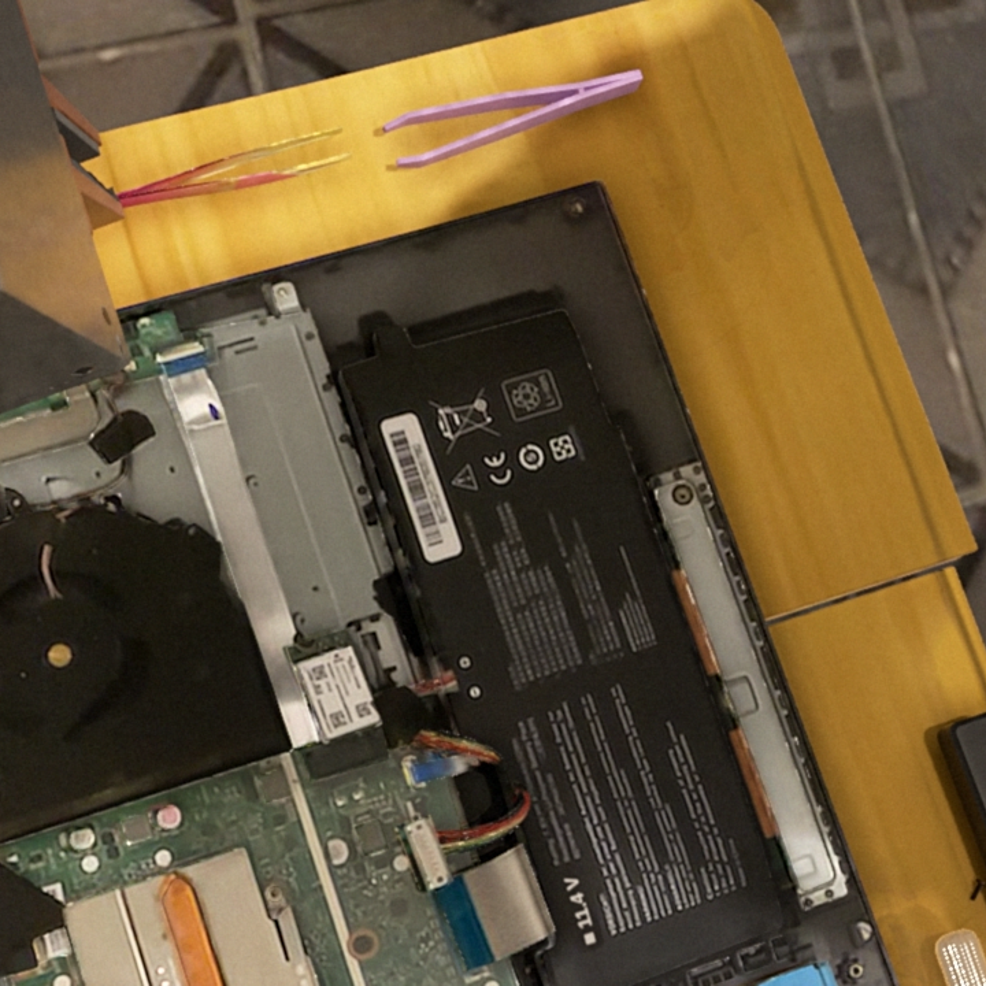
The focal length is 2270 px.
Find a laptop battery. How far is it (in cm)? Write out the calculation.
Location: (485, 559)
Opposite edges: (453, 336), (669, 970)
Apparent span = sqrt((669 - 453)^2 + (970 - 336)^2) = 670 px
Physical span: about 17.7 cm
Distance = focal length * physical span / apparent span = 2270 * 17.7 / 670 = 60.0 cm
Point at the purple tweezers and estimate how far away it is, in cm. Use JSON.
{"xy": [555, 96], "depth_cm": 65.0}
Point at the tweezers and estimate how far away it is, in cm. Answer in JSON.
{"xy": [170, 188], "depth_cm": 61.5}
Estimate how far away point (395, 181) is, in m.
0.638
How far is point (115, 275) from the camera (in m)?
0.613
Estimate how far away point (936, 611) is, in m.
0.644
